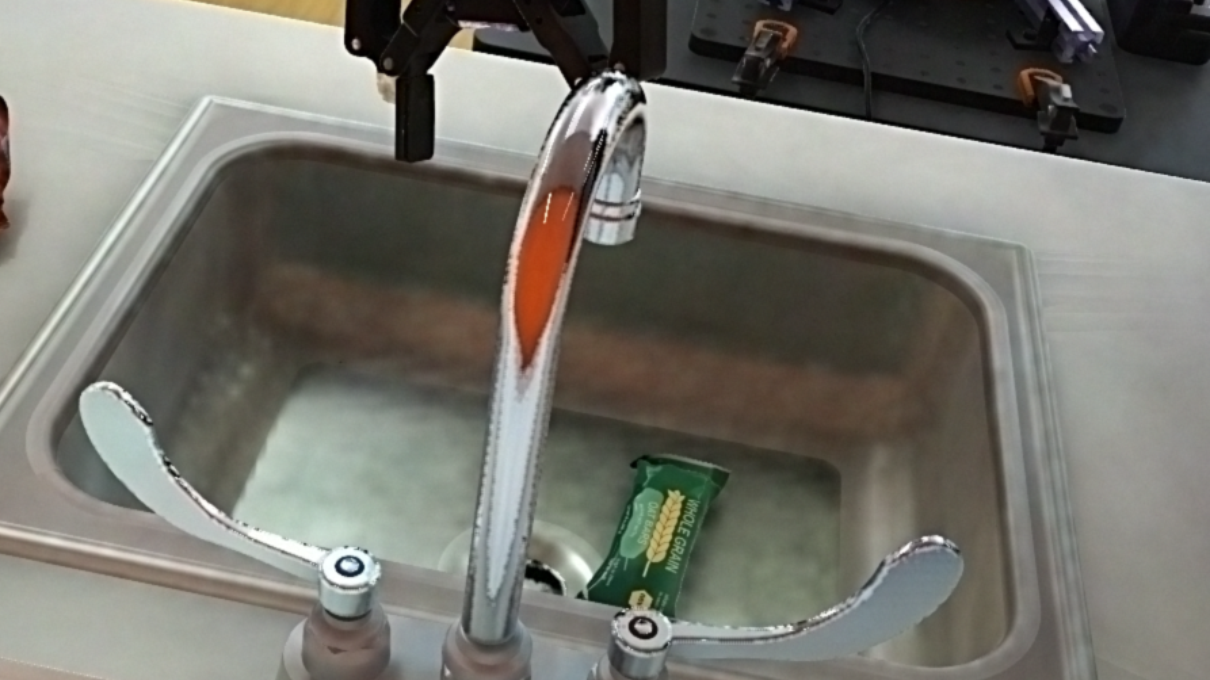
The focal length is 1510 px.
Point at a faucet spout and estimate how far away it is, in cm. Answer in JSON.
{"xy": [567, 191], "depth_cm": 41.2}
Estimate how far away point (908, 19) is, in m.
1.107
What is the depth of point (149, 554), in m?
0.599
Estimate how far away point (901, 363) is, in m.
0.858
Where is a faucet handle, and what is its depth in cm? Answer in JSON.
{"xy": [905, 581], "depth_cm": 50.4}
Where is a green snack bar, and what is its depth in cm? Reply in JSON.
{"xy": [660, 561], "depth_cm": 75.2}
